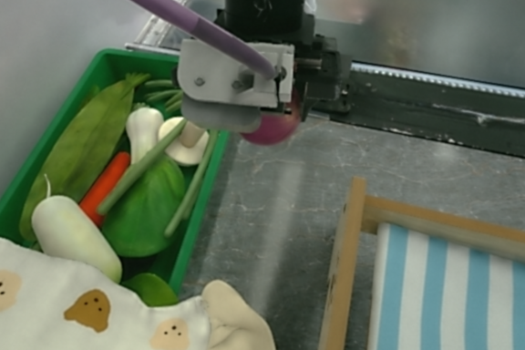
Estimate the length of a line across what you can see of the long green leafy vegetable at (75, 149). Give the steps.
True span ≈ 6.6 cm
Endpoints: (59, 139), (103, 167)
Span in the image = √((103 - 59)² + (167 - 139)²) = 52 px
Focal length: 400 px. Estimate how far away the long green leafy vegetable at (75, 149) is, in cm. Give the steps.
Depth = focal length · true span / span in the image = 400 · 6.6 / 52 = 50.8 cm
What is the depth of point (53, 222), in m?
0.428
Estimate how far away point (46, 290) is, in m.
0.345
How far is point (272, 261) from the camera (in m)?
0.490
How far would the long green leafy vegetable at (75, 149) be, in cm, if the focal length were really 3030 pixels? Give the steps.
Depth = focal length · true span / span in the image = 3030 · 6.6 / 52 = 384.6 cm
